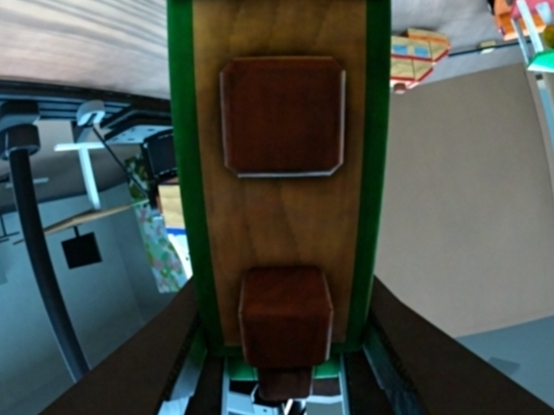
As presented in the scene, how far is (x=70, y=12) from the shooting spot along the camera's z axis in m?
0.189

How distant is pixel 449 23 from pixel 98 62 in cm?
45.0

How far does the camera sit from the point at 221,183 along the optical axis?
0.050m

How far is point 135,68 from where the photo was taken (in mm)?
330

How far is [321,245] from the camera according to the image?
0.178 ft

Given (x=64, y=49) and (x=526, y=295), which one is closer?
(x=64, y=49)

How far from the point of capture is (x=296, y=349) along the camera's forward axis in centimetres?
4.8

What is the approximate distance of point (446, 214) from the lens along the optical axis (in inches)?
33.99

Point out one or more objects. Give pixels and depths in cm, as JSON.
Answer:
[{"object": "green-edged wooden block", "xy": [272, 133], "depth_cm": 3.6}, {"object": "orange-trimmed wooden block", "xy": [438, 38], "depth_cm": 40.0}, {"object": "red-trimmed wooden block", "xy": [422, 69], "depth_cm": 39.9}]

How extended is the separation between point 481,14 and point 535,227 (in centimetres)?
67.8

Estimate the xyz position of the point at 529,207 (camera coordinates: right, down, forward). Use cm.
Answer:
(69.3, 0.0, 76.9)

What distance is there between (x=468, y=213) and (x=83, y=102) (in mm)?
908

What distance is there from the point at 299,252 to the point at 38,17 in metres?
0.255

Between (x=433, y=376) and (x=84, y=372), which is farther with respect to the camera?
(x=84, y=372)

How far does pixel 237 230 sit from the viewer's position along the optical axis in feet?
0.173

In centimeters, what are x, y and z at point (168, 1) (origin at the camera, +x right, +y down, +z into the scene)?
(-1.5, -2.8, 4.0)

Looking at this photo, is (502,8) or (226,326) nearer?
(226,326)

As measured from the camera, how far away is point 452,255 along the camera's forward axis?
87.3 centimetres
